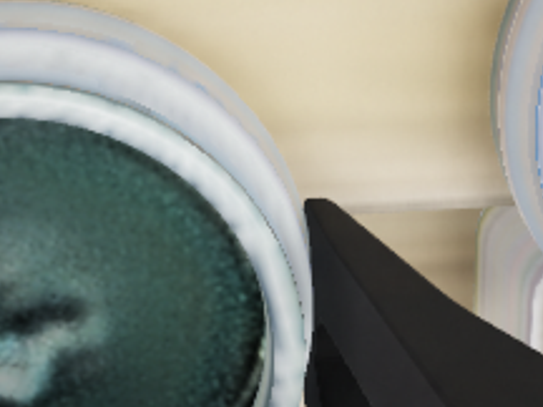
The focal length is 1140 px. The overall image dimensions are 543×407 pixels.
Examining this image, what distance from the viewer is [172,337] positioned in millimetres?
116

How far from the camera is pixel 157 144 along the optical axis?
0.334ft

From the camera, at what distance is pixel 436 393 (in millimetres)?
84

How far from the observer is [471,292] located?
212 mm

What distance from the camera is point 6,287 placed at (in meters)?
0.111

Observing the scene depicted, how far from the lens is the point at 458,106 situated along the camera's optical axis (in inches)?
5.96

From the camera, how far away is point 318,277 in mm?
121

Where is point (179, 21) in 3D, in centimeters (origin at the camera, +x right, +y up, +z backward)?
(-1.2, 2.3, -14.2)

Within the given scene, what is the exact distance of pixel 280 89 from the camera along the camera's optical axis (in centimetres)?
14.7

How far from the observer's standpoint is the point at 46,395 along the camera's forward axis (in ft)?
0.381
